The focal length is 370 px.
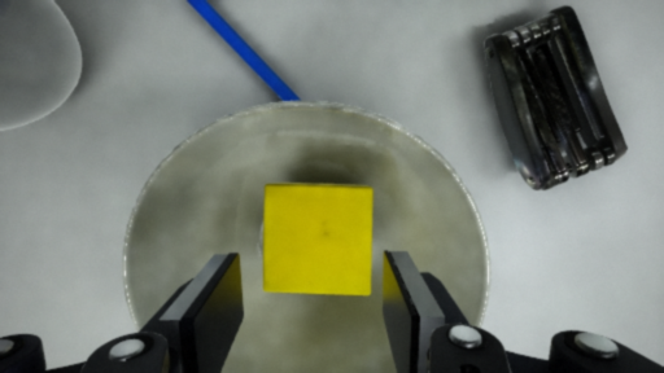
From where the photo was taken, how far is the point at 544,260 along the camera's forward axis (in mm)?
236

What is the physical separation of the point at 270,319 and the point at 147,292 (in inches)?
3.06

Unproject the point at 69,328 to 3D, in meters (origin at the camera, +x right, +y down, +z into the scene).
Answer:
(-0.178, 0.096, 0.249)

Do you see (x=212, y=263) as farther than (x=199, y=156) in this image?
No

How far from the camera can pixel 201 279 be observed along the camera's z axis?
88 mm

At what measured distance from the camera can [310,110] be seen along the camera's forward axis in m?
0.14

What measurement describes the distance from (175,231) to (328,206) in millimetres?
76

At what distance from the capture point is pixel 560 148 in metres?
0.22

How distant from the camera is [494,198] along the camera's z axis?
0.751 ft

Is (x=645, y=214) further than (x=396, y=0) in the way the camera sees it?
Yes

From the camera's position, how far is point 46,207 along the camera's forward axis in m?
0.23

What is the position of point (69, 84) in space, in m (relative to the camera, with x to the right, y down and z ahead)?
(-0.140, -0.054, 0.196)

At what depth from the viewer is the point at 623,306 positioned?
242mm

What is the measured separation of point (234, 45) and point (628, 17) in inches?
8.82

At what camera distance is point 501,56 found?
189 mm

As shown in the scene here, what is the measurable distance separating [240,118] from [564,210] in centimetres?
20.7

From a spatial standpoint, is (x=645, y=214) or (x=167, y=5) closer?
(x=167, y=5)
